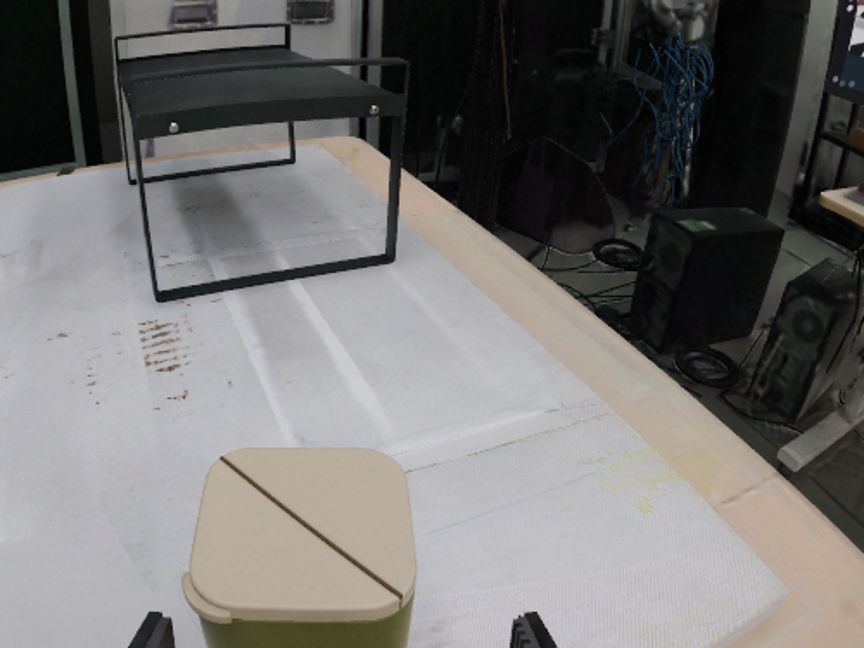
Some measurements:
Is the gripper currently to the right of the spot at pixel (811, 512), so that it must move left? No
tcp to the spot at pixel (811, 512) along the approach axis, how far ~7 inches
